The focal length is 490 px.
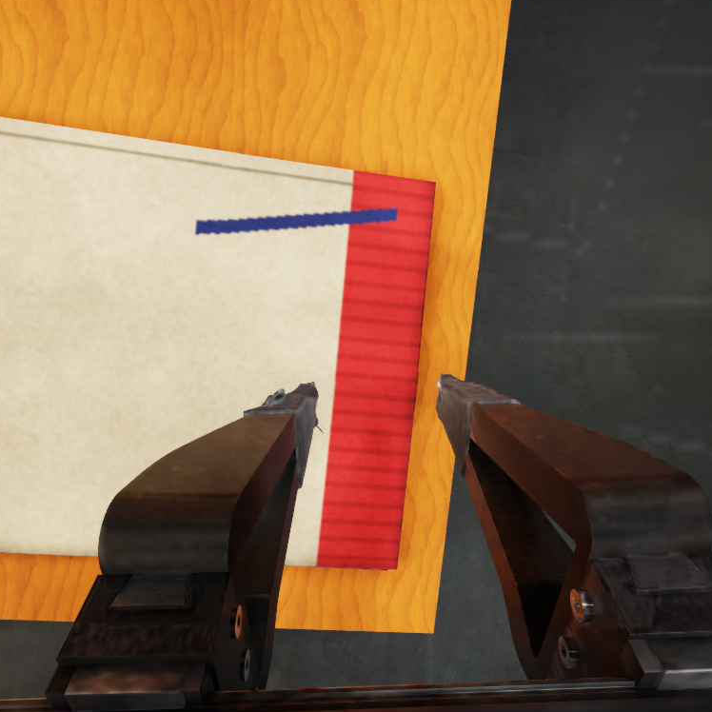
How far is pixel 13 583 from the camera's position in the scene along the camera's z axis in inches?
7.09

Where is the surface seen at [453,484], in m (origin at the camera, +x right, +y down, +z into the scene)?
(0.060, 0.079, 0.298)

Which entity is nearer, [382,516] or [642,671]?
[642,671]

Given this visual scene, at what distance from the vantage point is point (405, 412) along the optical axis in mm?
188

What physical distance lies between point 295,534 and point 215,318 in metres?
0.086

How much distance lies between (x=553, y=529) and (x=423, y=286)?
10.2 centimetres

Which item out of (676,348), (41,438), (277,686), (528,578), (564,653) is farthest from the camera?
(676,348)

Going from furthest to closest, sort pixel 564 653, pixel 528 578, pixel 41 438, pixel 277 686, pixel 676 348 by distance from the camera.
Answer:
pixel 676 348, pixel 277 686, pixel 41 438, pixel 528 578, pixel 564 653

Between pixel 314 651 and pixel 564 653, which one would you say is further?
pixel 314 651

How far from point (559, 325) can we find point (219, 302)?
216 millimetres

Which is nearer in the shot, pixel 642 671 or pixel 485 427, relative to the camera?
pixel 642 671

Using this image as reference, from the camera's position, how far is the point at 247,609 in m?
0.101

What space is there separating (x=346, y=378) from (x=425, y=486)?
5.8cm

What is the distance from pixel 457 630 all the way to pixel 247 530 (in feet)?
0.898

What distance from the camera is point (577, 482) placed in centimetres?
7.6

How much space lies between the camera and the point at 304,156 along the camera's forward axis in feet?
0.616

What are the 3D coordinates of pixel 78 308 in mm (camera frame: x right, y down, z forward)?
(-97, -16, 171)

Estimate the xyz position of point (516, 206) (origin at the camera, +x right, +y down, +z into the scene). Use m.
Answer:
(0.097, -0.091, 0.296)

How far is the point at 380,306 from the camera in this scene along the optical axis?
185 mm

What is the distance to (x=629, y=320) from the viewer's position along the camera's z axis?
1.013 ft

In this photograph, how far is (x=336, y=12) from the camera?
187 mm

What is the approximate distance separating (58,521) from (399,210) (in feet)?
0.547

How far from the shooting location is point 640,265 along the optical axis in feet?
1.011
